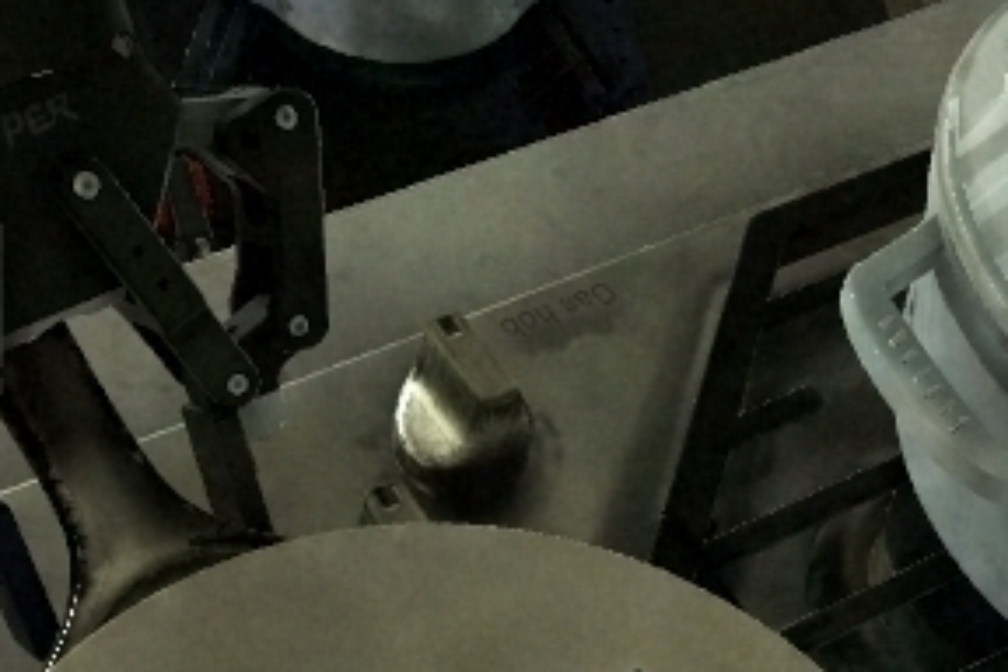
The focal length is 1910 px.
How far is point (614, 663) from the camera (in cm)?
39.0
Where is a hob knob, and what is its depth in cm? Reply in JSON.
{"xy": [477, 449], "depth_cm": 58.6}
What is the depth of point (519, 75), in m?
1.030
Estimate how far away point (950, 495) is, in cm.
53.2
